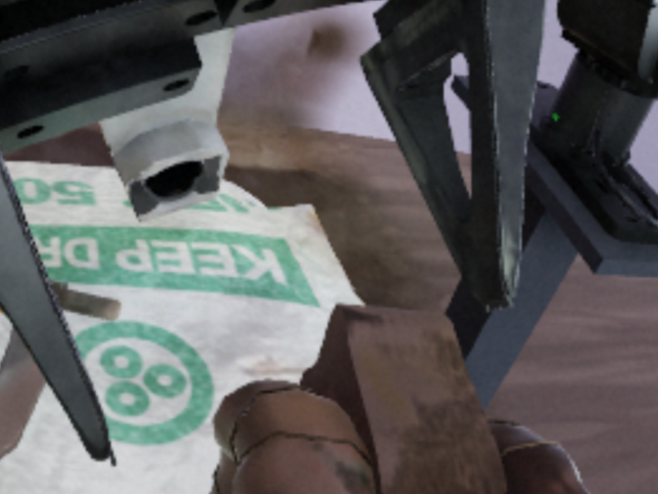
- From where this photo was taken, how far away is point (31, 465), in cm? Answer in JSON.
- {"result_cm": 23.0}
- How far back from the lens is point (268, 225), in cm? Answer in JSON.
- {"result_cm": 37.2}
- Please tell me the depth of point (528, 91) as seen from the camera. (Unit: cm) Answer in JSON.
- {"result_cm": 15.4}
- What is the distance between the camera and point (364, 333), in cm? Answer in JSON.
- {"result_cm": 15.1}
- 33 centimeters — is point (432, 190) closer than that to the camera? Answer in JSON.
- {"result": true}
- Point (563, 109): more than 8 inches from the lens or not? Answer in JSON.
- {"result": true}
